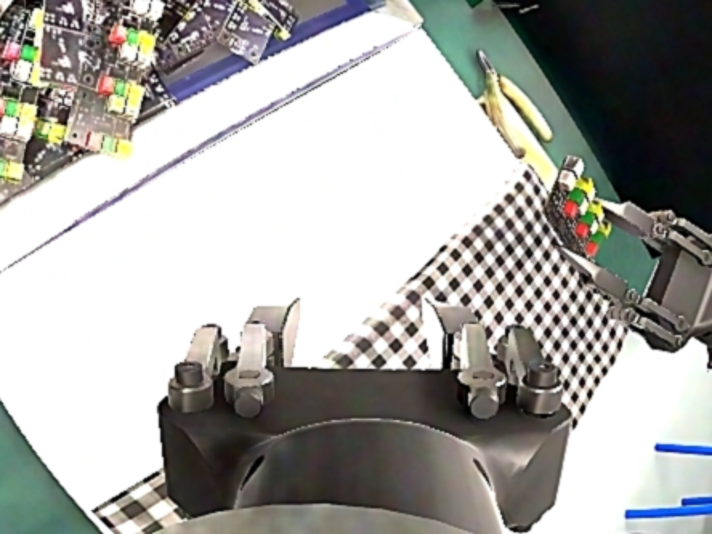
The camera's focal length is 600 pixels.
Prompt: the point at [600, 275] or the point at [52, 436] closer to fingers
Response: point at [52, 436]

Prompt: How much do the fingers need to go left or right to get in line with the circuit board strip seen at [109, 98]? (in inches)
Response: left: 5.7

Prompt: How should I move, left or right, to get my gripper in line with the point at [79, 164]?
Response: left

Prompt: Distance between end-effector fingertips and the flat white sheet seen at [356, 193]? (in inches) Just the number.
Response: 8.1

Prompt: What forward distance along the tool axis separates the fingertips from the circuit board strip seen at [109, 98]? (in inches) Just the number.
Response: 3.9

Prompt: Is the gripper going to be short of the point at [79, 164] even after moving 6 inches in the direction it points? (yes/no)
Response: no

